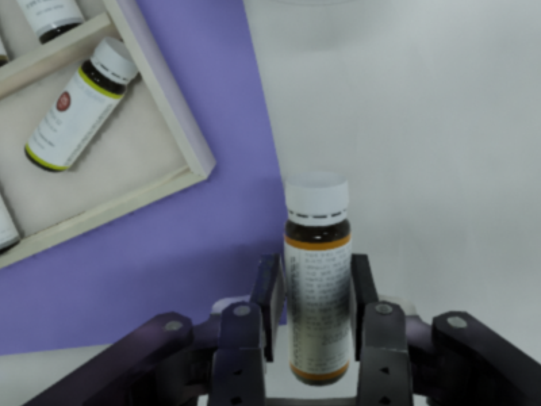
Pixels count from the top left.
Does the white vial near (x=315, y=292) lie farther from the camera than the point at (x=72, y=324)?
Answer: No
Using depth, how far is the white vial near (x=315, y=292) from the point at (x=135, y=223)? Round it. Say it as you would aloud.
Answer: Six inches
Work out how far the point at (x=273, y=106) is from the point at (x=265, y=307). Round it. Say it as you would aloud.
Answer: Five inches
distance from camera to the point at (x=135, y=223)? Round it. Say it as you would aloud.
Answer: Eleven inches
